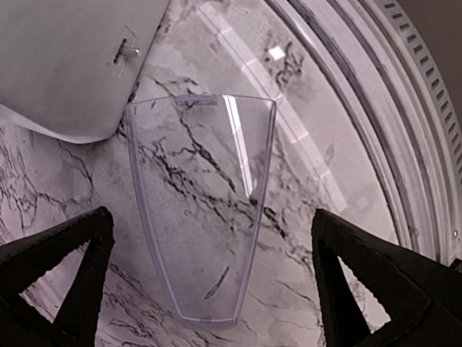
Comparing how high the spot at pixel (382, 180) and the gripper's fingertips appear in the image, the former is higher.
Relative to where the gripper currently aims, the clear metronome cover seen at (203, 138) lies 0 centimetres left and 3 centimetres up.
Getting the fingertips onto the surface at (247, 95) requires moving 2 centimetres right, 4 centimetres up and 5 centimetres forward.
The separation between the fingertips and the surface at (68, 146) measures 10 centimetres.
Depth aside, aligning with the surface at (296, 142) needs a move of 5 centimetres right and 2 centimetres up.
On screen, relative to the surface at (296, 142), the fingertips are lower.
